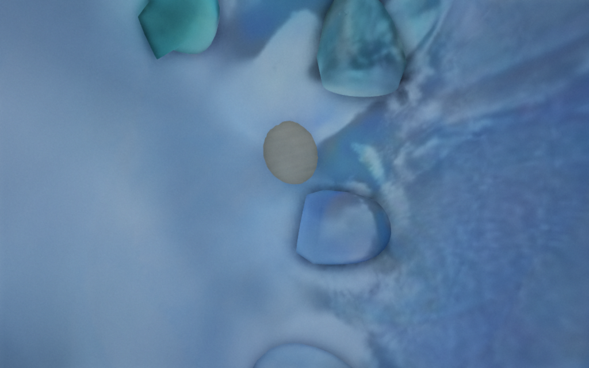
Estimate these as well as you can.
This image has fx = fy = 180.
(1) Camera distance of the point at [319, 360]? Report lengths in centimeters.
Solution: about 5.9 centimeters
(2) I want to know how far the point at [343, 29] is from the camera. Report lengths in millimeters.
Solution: about 72 millimeters
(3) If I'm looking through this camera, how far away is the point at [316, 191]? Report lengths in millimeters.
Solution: about 119 millimeters
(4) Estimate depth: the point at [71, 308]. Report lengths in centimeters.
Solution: about 3.5 centimeters
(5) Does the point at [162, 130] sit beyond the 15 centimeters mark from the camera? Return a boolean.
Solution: false
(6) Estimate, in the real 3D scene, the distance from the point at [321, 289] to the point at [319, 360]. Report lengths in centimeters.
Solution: about 2.7 centimeters
